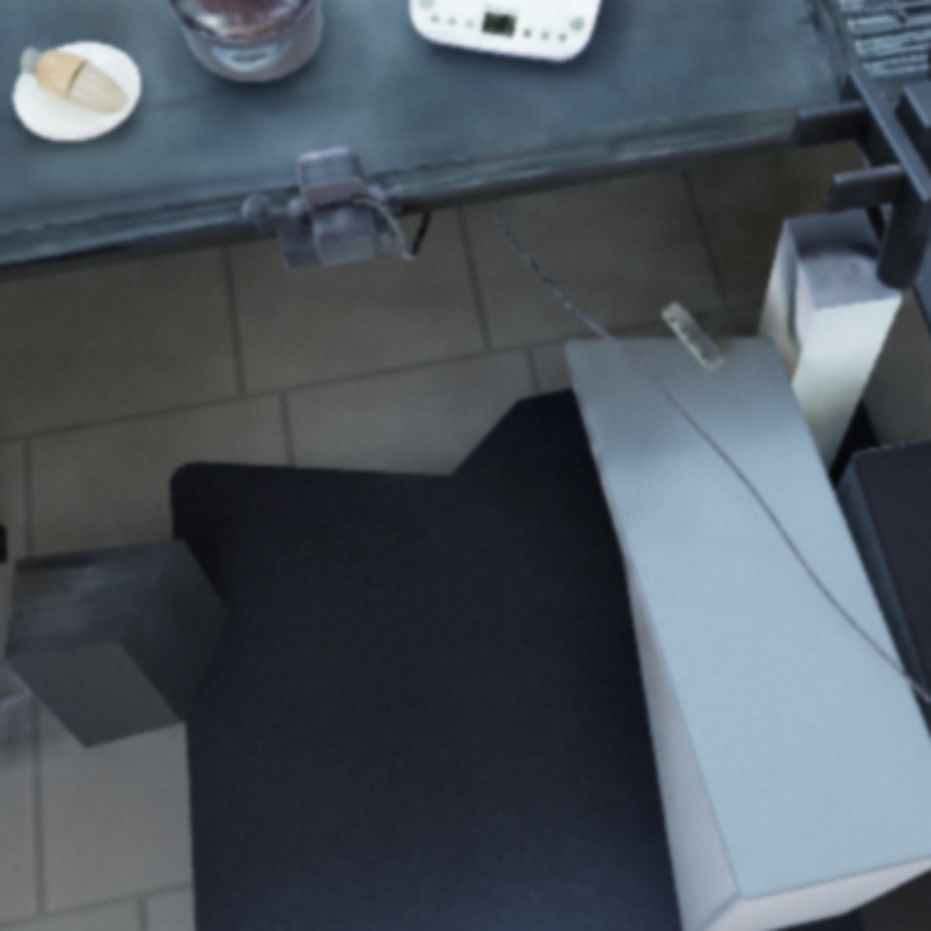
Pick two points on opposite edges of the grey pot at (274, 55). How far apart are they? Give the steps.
Physical size: about 10.5 cm
Opposite edges: (192, 50), (322, 26)
Size in pixels = sqrt((322 - 192)^2 + (50 - 26)^2) = 132 px
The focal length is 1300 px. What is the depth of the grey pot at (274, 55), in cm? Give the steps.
Distance = focal length * physical size / size in pixels = 1300 * 10.5 / 132 = 103.4 cm
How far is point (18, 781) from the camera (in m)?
1.55
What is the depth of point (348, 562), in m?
1.67
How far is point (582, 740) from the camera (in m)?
1.57
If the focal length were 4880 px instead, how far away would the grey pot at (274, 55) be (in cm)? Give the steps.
Distance = focal length * physical size / size in pixels = 4880 * 10.5 / 132 = 388.2 cm
